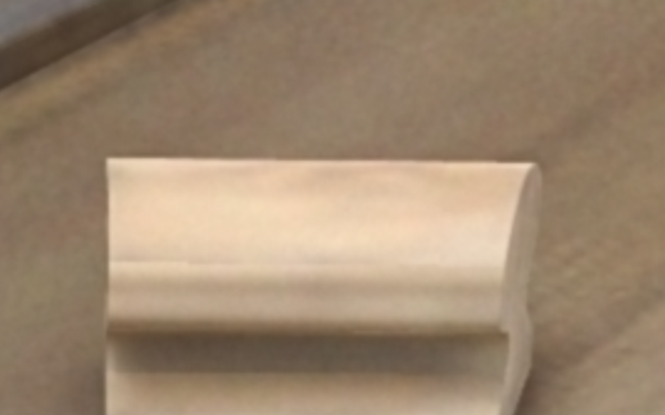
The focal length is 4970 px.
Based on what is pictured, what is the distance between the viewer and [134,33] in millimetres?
718

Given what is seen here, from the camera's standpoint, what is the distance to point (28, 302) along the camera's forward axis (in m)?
0.625

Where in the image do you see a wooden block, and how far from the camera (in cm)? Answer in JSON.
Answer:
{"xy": [243, 282], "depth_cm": 57.3}

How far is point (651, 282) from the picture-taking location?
63.7cm

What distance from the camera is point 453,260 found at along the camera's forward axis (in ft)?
1.885

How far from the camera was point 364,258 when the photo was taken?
1.884 ft

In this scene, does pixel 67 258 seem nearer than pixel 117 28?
Yes

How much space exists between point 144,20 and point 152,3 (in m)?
0.023

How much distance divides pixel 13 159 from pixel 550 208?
73 mm

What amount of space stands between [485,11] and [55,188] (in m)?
0.095

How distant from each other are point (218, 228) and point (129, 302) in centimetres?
1.4

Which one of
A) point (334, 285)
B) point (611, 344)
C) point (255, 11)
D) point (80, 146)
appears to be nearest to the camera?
point (334, 285)

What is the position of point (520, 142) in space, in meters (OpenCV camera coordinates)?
(0.026, -0.009, 0.682)

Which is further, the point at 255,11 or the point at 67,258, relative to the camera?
the point at 255,11

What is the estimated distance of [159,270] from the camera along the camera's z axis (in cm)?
57.2

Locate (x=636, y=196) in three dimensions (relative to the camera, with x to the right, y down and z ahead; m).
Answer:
(0.041, -0.001, 0.665)

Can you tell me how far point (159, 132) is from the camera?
0.681 meters

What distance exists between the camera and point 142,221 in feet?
1.889
